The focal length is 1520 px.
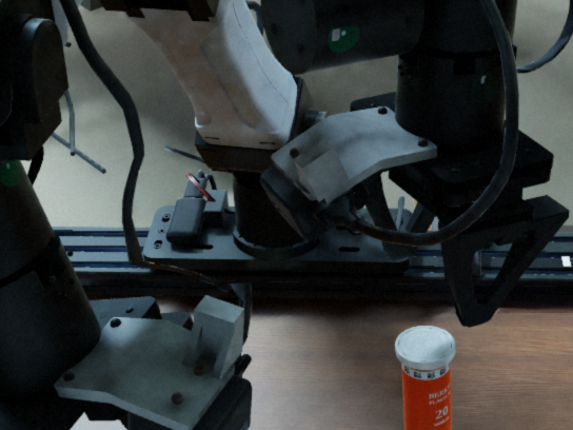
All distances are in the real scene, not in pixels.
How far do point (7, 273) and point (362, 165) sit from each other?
20.4cm

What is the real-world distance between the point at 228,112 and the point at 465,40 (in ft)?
0.901

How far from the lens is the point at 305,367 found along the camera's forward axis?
1.080 meters

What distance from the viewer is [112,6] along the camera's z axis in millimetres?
861

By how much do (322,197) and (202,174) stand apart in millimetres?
475

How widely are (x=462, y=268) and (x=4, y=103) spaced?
289 mm

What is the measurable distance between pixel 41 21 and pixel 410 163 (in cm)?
25.0

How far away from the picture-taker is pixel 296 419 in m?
1.035

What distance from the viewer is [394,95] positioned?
833 mm

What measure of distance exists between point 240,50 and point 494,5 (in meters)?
0.295

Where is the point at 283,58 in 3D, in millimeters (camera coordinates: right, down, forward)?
(-1, -76, 734)

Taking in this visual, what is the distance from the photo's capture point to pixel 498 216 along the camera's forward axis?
76.6 centimetres

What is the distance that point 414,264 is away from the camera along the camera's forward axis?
1.136 meters

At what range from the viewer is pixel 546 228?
78.9 centimetres

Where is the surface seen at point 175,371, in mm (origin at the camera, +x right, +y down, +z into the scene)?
(-47, 65, 641)

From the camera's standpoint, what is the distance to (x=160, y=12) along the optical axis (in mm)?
864

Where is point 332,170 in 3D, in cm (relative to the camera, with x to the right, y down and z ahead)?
(2.2, -2.2, 74.6)

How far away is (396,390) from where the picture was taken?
1053mm
